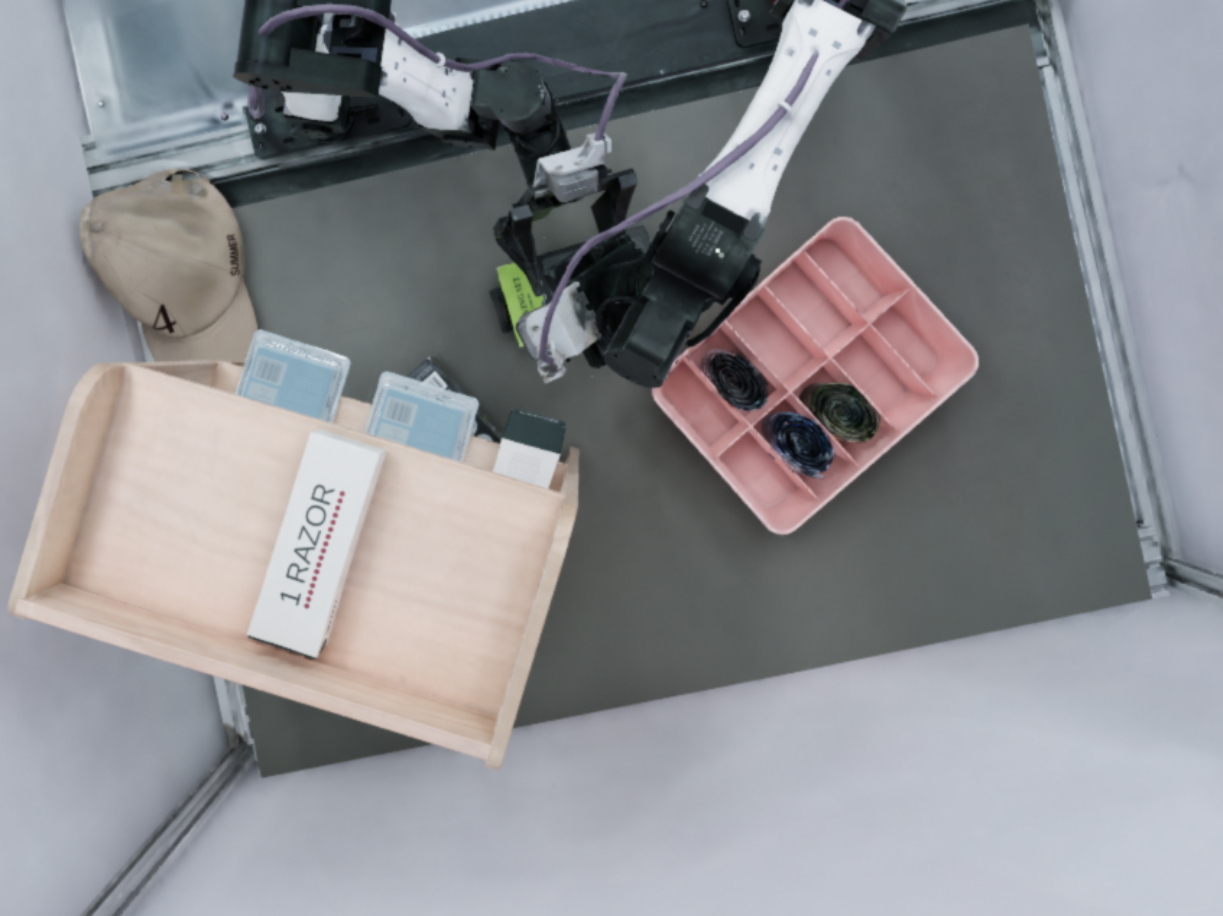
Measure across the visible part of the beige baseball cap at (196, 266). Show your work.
Actual span ≈ 16.2 cm
Endpoints: (115, 300), (244, 247)
Apparent span = √((244 - 115)² + (300 - 247)²) = 139 px
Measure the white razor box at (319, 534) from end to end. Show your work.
Actual span ≈ 17.0 cm
Endpoints: (284, 648), (349, 439)
Apparent span = √((349 - 284)² + (648 - 439)²) = 219 px
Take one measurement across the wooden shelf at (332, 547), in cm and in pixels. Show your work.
Actual span ≈ 39.8 cm
Endpoints: (50, 462), (547, 612)
Apparent span = √((547 - 50)² + (612 - 462)²) = 519 px
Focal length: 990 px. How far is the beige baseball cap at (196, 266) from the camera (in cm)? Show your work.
Distance = focal length · actual span / apparent span = 990 · 16.2 / 139 = 115.4 cm
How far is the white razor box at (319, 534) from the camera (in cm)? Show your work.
Distance = focal length · actual span / apparent span = 990 · 17.0 / 219 = 76.8 cm
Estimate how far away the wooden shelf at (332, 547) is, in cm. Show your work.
Distance = focal length · actual span / apparent span = 990 · 39.8 / 519 = 75.9 cm
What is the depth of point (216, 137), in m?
1.247
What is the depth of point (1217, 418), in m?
1.103
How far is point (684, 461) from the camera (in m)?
1.219
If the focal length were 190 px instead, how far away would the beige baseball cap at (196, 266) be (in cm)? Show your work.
Distance = focal length · actual span / apparent span = 190 · 16.2 / 139 = 22.1 cm
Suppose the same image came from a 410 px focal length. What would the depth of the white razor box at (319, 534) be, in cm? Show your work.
Distance = focal length · actual span / apparent span = 410 · 17.0 / 219 = 31.8 cm
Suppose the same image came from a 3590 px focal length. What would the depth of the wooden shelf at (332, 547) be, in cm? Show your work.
Distance = focal length · actual span / apparent span = 3590 · 39.8 / 519 = 275.3 cm
